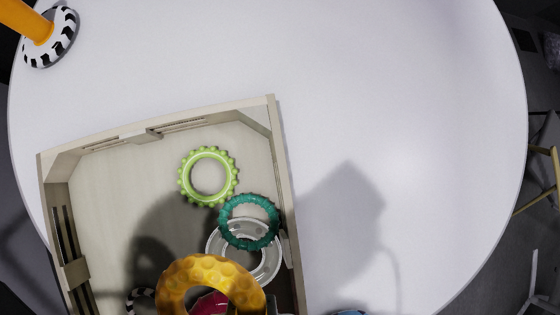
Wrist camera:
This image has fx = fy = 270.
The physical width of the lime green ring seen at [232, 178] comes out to 6.1 centimeters.
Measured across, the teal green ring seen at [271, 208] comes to 6.2 centimeters.
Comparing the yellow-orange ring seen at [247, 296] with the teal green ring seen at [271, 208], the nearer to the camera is the yellow-orange ring.
